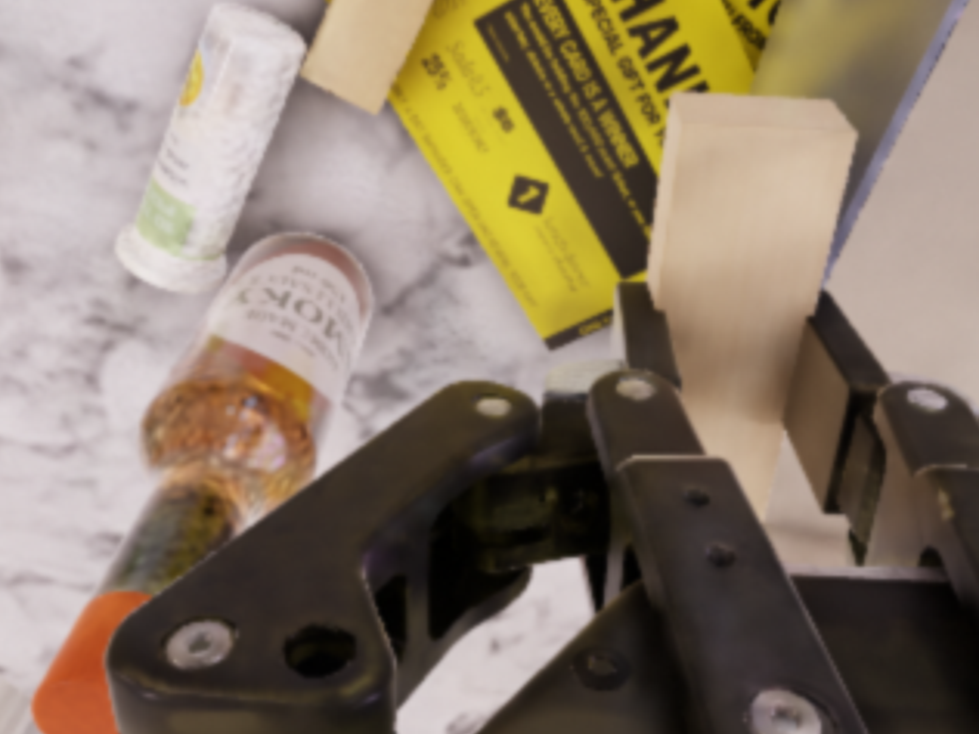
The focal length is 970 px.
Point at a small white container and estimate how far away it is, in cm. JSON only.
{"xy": [230, 51], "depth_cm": 27.4}
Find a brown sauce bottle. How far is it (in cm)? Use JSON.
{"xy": [314, 317], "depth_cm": 29.2}
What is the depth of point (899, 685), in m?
0.083
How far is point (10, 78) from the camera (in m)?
0.312
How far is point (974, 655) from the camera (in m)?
0.087
